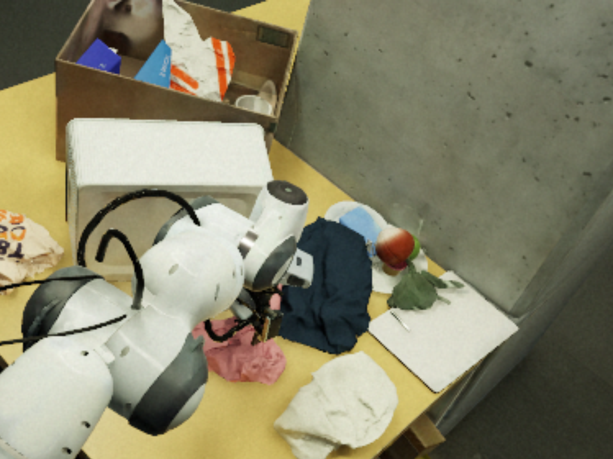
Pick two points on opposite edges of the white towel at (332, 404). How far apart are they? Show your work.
True size ~ 15.4 cm
Endpoints: (311, 376), (363, 445)
Size in pixels = sqrt((363 - 311)**2 + (445 - 376)**2) = 86 px
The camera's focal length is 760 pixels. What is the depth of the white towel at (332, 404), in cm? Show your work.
Distance from the camera = focal length * true size / size in pixels = 760 * 15.4 / 86 = 136.1 cm
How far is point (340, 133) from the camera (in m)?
1.781
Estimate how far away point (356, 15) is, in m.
1.601
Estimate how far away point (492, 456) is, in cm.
232.0
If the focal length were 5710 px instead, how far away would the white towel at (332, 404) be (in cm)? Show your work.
Distance from the camera = focal length * true size / size in pixels = 5710 * 15.4 / 86 = 1022.5 cm
